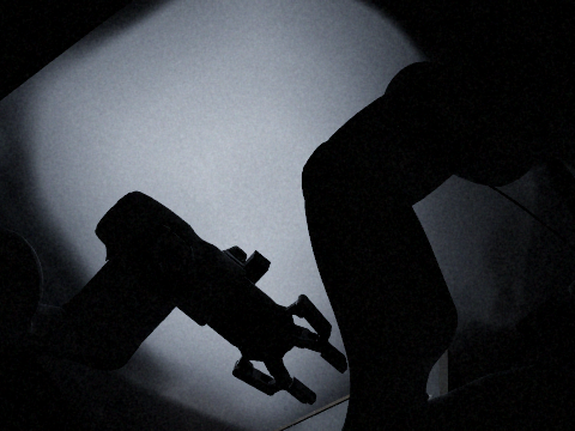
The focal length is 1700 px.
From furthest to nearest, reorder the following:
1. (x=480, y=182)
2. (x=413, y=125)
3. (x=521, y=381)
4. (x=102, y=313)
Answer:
(x=102, y=313), (x=480, y=182), (x=413, y=125), (x=521, y=381)

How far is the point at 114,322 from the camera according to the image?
77.74 inches

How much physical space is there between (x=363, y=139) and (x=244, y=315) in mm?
437

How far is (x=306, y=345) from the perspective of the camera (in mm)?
2087

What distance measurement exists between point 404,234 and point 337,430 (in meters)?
0.629

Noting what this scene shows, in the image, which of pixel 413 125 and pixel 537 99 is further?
pixel 537 99

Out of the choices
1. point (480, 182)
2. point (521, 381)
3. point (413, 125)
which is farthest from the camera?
point (480, 182)

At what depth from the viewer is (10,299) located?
177.9 centimetres

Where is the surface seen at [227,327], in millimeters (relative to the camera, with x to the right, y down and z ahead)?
(-73, 136, 2065)

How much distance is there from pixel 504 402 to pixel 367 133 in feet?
1.047

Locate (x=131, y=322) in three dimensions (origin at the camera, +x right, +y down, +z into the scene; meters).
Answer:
(-0.181, 0.124, 1.974)

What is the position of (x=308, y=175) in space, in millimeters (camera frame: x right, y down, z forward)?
(22, -41, 1750)

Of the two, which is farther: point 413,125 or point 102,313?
point 102,313

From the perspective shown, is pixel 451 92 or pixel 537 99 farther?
pixel 537 99

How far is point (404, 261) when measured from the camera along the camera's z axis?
158.9cm

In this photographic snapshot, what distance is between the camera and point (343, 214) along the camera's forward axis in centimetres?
160.9

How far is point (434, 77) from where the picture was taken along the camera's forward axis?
5.472 feet

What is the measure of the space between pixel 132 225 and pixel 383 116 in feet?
1.473

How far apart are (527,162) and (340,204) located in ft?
0.996

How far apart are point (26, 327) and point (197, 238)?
0.285 metres

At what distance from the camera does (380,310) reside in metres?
1.575

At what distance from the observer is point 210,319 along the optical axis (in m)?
2.057

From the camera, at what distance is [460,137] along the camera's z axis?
5.412ft
